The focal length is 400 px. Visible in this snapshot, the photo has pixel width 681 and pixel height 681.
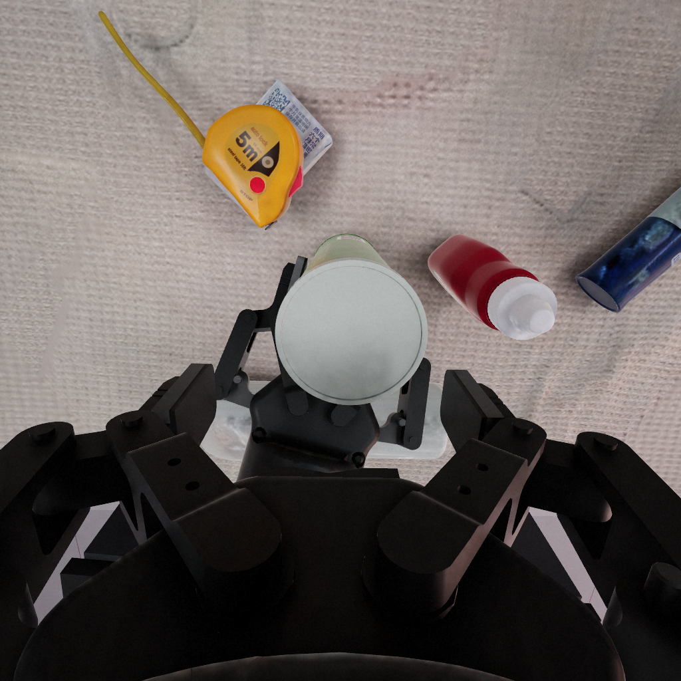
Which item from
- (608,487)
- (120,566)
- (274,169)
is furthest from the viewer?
(274,169)

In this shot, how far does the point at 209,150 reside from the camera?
0.915 ft

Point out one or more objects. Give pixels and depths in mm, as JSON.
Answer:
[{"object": "red bottle", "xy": [479, 263], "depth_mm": 282}, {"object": "yellow tape measure", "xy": [269, 181], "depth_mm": 284}]

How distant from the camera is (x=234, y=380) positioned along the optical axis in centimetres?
24.3

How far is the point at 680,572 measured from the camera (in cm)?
6.4

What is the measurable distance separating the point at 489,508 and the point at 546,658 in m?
0.021

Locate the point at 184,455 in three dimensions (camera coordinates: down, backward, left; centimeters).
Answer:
(2.3, -8.1, 3.2)

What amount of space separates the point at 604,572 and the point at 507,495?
0.033 meters

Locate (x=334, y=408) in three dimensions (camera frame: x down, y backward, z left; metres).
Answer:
(0.041, -0.241, 0.004)

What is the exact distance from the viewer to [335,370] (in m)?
0.186

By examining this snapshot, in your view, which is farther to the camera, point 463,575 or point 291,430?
point 291,430

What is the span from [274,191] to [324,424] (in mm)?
169

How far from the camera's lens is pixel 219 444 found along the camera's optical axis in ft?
1.181

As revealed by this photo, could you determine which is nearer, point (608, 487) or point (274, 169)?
point (608, 487)

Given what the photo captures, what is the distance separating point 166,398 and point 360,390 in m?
0.095

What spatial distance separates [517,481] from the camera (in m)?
0.081

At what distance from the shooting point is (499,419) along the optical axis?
0.112 meters

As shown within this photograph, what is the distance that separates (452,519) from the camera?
0.209ft
